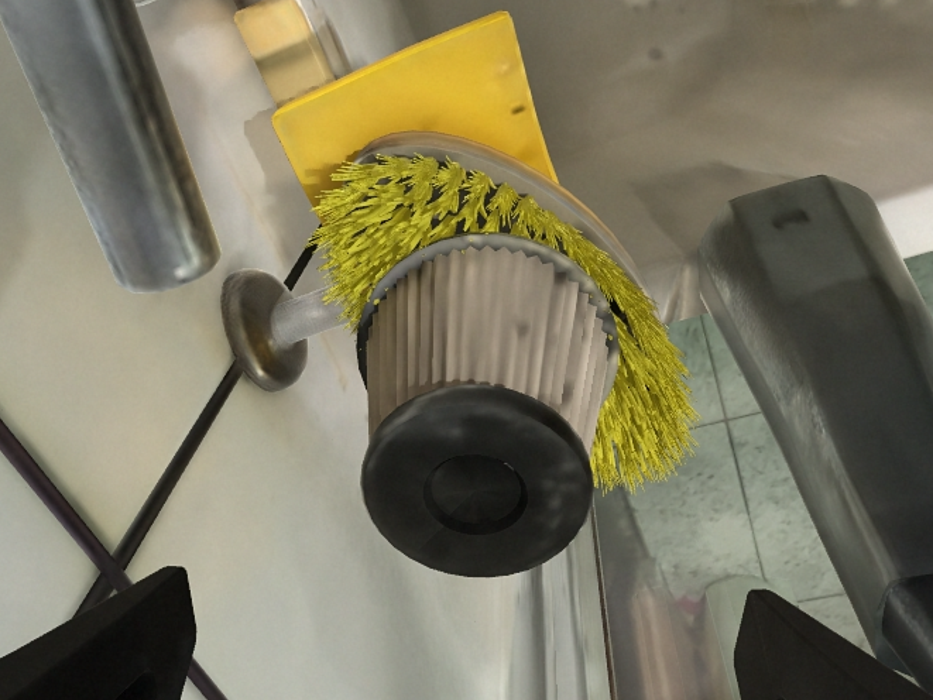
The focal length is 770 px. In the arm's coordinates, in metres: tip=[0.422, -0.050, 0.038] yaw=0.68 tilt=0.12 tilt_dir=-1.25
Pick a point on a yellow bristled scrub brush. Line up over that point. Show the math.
Yellow bristled scrub brush: pixel (446, 198)
Where the gripper would land: (477, 432)
Offset right in the image ≈ -0.011 m
Offset up in the image ≈ 0.024 m
Image right, in the arm's axes = (cos(yaw), sin(yaw)) = (cos(0.68), sin(0.68)) = (0.778, 0.629)
Image up, in the arm's axes = (-sin(yaw), cos(yaw)) = (-0.629, 0.778)
Move = offset right × image right + offset up × image up = -0.011 × (0.778, 0.629) + 0.024 × (-0.629, 0.778) = (-0.024, 0.012) m
Target = tip + move = (0.422, -0.050) + (-0.024, 0.012) = (0.398, -0.038) m
Length of the move = √((-0.024)² + 0.012²) = 0.027 m
Lined up already (within 0.02 m)? 0.027 ≥ 0.02, so no
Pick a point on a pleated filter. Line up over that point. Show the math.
Pleated filter: pixel (508, 314)
Where the gripper would land: (477, 432)
Offset right in the image ≈ 0.005 m
Offset up in the image ≈ 0.010 m
Image right, in the arm's axes = (cos(yaw), sin(yaw)) = (cos(0.68), sin(0.68)) = (0.778, 0.629)
Image up, in the arm's axes = (-sin(yaw), cos(yaw)) = (-0.629, 0.778)
Move = offset right × image right + offset up × image up = 0.005 × (0.778, 0.629) + 0.010 × (-0.629, 0.778) = (-0.002, 0.011) m
Target = tip + move = (0.422, -0.050) + (-0.002, 0.011) = (0.420, -0.039) m
Length of the move = √((-0.002)² + 0.011²) = 0.011 m
Lined up already (within 0.02 m)? 0.011 < 0.02, so yes
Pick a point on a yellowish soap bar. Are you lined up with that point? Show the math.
Yellowish soap bar: pixel (285, 30)
Where the gripper would land: (477, 432)
Offset right in the image ≈ -0.093 m
Offset up in the image ≈ 0.043 m
Image right, in the arm's axes = (cos(yaw), sin(yaw)) = (cos(0.68), sin(0.68)) = (0.778, 0.629)
Image up, in the arm's axes = (-sin(yaw), cos(yaw)) = (-0.629, 0.778)
Move = offset right × image right + offset up × image up = -0.093 × (0.778, 0.629) + 0.043 × (-0.629, 0.778) = (-0.099, -0.025) m
Target = tip + move = (0.422, -0.050) + (-0.099, -0.025) = (0.323, -0.075) m
Length of the move = √((-0.099)² + (-0.025)²) = 0.102 m
Lined up (within 0.02 m)? 0.102 ≥ 0.02, so no
